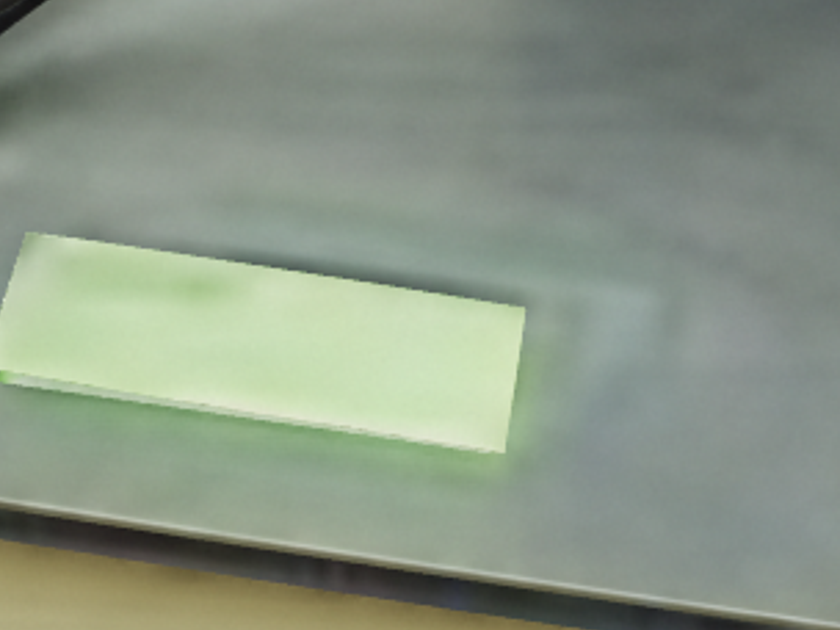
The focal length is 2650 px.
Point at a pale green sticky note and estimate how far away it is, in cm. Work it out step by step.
Location: (308, 368)
Endpoints: (3, 305), (516, 380)
Span in pixels = sqrt((516 - 3)^2 + (380 - 305)^2) = 518 px
Real span: about 6.7 cm
Depth = focal length * real span / span in pixels = 2650 * 6.7 / 518 = 34.3 cm
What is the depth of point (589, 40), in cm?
39.5
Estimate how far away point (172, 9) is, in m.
0.398
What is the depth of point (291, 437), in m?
0.335
